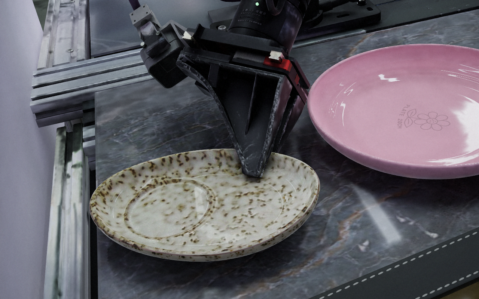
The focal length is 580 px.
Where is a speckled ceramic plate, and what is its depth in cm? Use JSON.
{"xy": [216, 209], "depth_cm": 42.9}
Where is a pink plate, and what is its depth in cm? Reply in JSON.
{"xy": [408, 89], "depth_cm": 55.0}
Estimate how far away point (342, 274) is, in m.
0.382
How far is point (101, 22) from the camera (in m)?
0.801
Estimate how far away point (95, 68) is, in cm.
69.0
